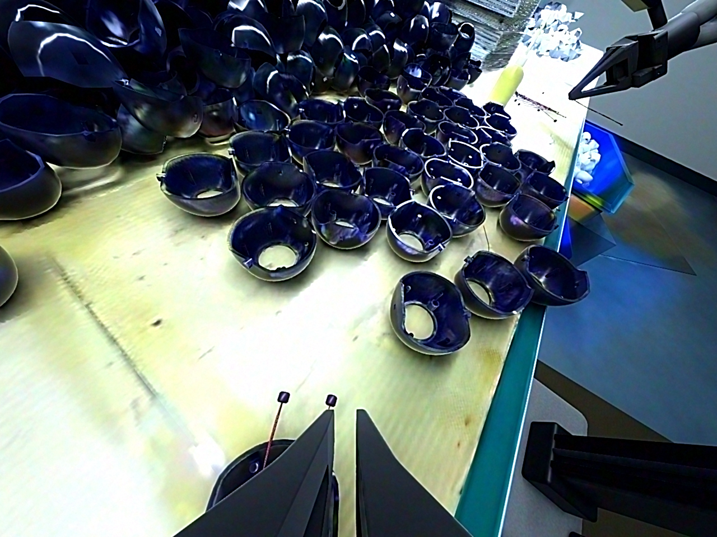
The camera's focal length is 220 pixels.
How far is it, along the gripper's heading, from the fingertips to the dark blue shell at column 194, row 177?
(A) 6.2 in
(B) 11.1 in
A
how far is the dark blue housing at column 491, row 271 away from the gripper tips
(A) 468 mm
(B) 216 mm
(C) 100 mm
B
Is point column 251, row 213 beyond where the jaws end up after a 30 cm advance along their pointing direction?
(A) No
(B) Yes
A
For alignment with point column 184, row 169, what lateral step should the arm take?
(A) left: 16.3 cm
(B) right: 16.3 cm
A
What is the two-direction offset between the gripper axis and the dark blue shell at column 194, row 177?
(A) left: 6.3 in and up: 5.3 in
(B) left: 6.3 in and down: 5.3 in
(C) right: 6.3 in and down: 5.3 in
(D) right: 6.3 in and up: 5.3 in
A
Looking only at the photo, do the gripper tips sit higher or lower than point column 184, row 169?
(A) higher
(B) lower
B
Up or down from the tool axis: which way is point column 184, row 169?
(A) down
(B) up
B
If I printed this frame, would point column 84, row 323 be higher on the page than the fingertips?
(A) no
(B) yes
B
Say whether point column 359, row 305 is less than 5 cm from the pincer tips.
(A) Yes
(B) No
B
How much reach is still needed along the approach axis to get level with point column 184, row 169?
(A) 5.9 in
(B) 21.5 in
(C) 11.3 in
A
